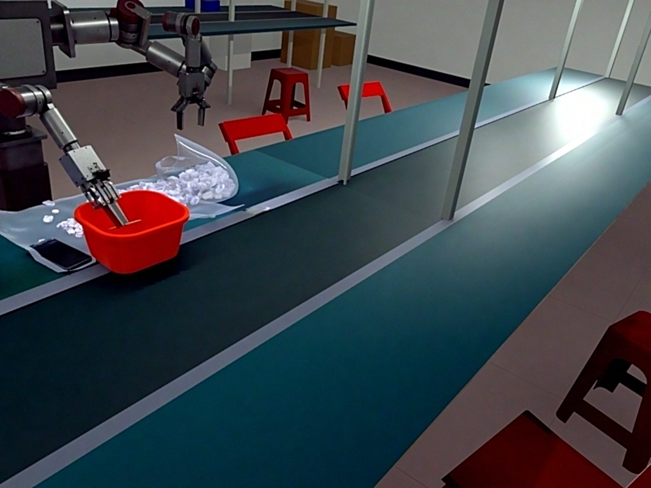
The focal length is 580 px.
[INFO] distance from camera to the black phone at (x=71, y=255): 1.5 meters
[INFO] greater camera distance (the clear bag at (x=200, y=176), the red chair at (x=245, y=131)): the red chair
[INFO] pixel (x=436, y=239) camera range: 1.8 meters
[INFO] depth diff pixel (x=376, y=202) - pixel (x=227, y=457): 1.1 meters
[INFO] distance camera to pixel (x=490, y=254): 1.8 meters
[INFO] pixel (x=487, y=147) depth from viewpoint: 2.8 meters
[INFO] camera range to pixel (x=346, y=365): 1.3 meters
